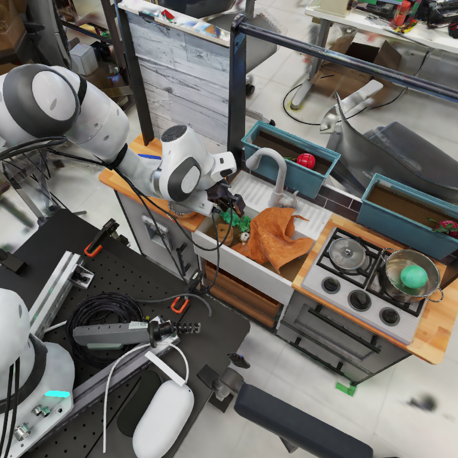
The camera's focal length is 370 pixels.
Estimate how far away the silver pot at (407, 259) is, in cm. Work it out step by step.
Actual size ≈ 13.3 cm
Edges: (411, 250), (411, 302)
Apparent size = 302 - 250 = 52 px
Depth = focal length · actual size / apparent size = 370 · 13.3 / 52 = 94.6 cm
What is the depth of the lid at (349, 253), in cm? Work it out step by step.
Actual size ≈ 9.9 cm
Edges: (329, 253), (365, 253)
Apparent size = 365 - 329 = 36 px
Depth = focal length · actual size / apparent size = 370 · 9.9 / 36 = 101.8 cm
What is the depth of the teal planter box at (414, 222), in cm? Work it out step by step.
Actual size ≈ 14.5 cm
Edges: (405, 244), (426, 193)
Apparent size = √((426 - 405)² + (244 - 193)²) = 55 px
Depth = focal length · actual size / apparent size = 370 · 14.5 / 55 = 97.5 cm
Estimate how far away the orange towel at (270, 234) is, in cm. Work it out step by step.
Actual size ≈ 17.3 cm
Edges: (251, 220), (299, 256)
Apparent size = √((299 - 251)² + (256 - 220)²) = 60 px
Depth = focal length · actual size / apparent size = 370 · 17.3 / 60 = 106.7 cm
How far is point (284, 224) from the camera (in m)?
1.046
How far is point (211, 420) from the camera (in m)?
1.346
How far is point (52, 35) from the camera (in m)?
1.477
